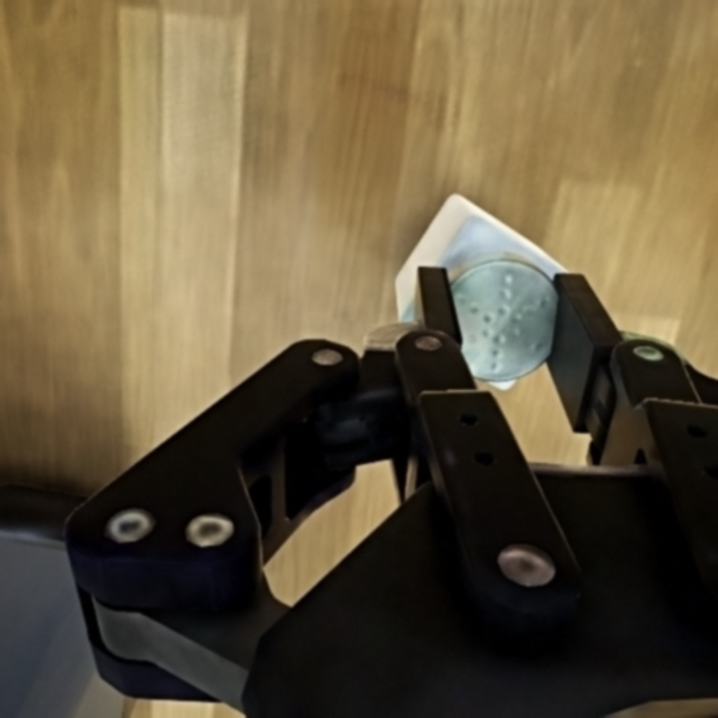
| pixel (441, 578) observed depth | 3.2 in |
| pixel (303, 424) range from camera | 5.1 in |
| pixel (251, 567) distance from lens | 3.3 in |
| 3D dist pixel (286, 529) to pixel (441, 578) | 1.6 in |
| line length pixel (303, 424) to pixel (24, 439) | 7.4 in |
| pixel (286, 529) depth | 4.6 in |
